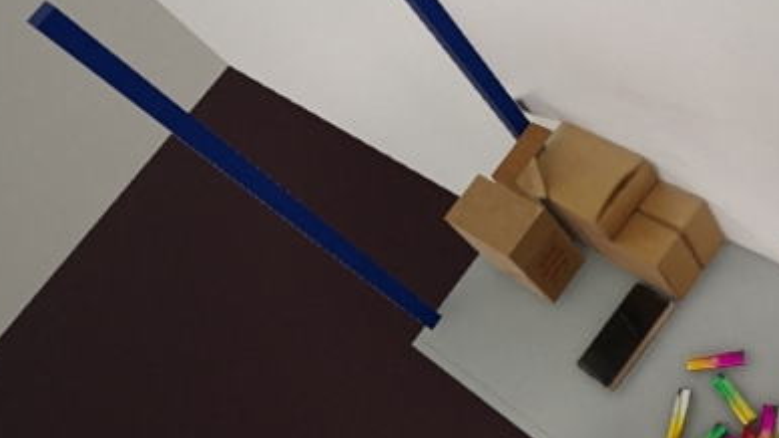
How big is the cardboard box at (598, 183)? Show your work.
Real size ≈ 18.0 cm
Edge pixels: (538, 152), (640, 205)
Apparent size = √((640 − 538)² + (205 − 152)²) = 115 px
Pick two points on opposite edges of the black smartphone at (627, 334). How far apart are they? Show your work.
Real size ≈ 16.0 cm
Edge pixels: (595, 379), (658, 293)
Apparent size = √((658 − 595)² + (379 − 293)²) = 107 px
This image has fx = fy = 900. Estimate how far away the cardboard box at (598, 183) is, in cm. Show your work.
Distance = focal length × real size / apparent size = 900 × 18.0 / 115 = 140.9 cm
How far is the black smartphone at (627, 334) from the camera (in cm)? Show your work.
Distance = focal length × real size / apparent size = 900 × 16.0 / 107 = 134.6 cm
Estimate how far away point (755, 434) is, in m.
1.192
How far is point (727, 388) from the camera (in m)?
1.238
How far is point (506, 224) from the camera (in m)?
1.345
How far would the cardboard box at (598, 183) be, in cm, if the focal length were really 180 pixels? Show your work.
Distance = focal length × real size / apparent size = 180 × 18.0 / 115 = 28.2 cm
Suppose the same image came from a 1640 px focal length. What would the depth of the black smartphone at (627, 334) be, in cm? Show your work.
Distance = focal length × real size / apparent size = 1640 × 16.0 / 107 = 245.2 cm
